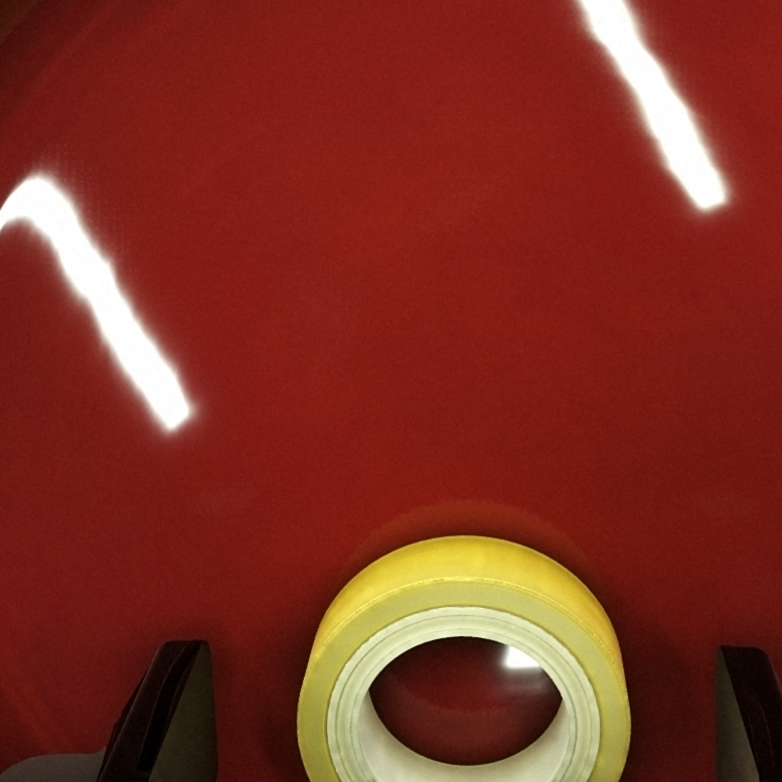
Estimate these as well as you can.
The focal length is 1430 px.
(1) Lining up with point [114, 11] — what's the left/right and up/down move for the gripper?
A. right: 2 inches / up: 4 inches B. left: 2 inches / up: 4 inches C. left: 2 inches / down: 4 inches D. right: 2 inches / down: 4 inches
Solution: B
(2) How long is a straight line from the fingertips to point [163, 80]?
A. 4 inches B. 2 inches
Solution: A
(3) Estimate the camera's range to point [114, 11].
A. 11 inches B. 7 inches
Solution: B
